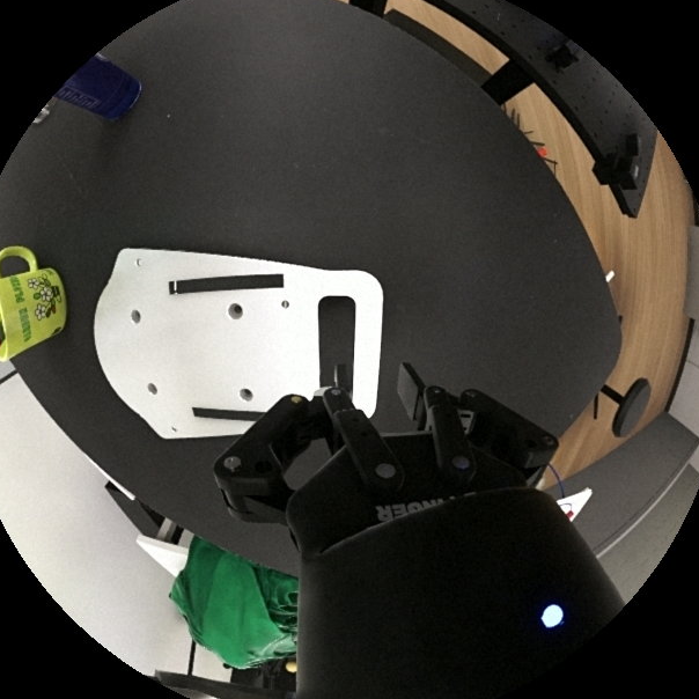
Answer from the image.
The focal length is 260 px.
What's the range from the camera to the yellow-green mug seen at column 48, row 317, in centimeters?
15 centimeters, roughly.
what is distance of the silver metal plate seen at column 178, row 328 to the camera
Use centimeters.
The silver metal plate seen at column 178, row 328 sits about 18 centimeters away.
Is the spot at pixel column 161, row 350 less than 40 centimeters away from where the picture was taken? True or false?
true
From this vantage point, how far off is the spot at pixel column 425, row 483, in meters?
0.07 meters, roughly.
